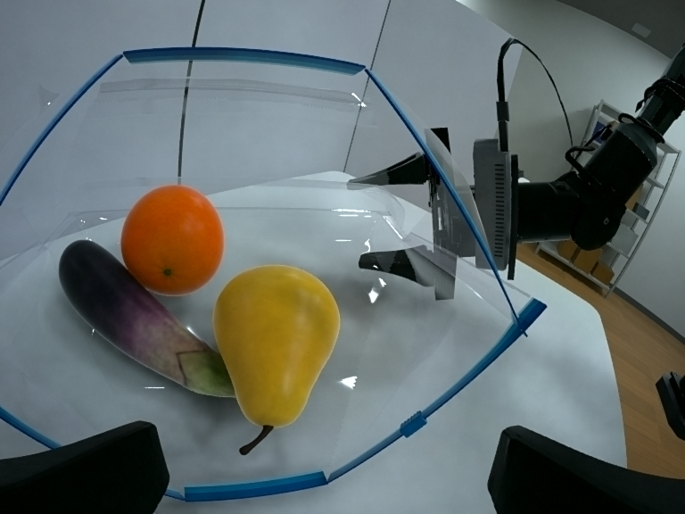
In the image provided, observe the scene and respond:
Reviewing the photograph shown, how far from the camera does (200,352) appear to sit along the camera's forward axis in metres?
0.151

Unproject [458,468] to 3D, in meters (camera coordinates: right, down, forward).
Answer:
(0.076, 0.139, 0.159)

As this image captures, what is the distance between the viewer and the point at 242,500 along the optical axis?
0.118 m

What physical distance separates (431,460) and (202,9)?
0.469 m

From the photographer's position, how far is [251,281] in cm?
14.6

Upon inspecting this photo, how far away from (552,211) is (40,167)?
1.584ft

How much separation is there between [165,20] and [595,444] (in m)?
0.599

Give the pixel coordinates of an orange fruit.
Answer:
(192,253)

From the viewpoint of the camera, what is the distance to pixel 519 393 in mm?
227

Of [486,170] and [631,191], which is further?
[631,191]

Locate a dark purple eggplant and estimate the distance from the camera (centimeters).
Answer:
(150,345), 14.0 centimeters

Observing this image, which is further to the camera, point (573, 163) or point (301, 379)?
point (573, 163)

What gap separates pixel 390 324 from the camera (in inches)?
10.61

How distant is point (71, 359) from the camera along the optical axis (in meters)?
0.144

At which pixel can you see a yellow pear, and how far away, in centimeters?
(272,365), 13.0 centimeters

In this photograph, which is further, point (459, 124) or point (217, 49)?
point (459, 124)

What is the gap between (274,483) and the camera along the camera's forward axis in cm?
11.3

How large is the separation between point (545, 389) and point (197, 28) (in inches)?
20.86

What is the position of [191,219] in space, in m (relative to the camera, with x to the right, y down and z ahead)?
(-0.091, -0.023, 0.170)

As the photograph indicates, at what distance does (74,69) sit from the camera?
0.172 meters
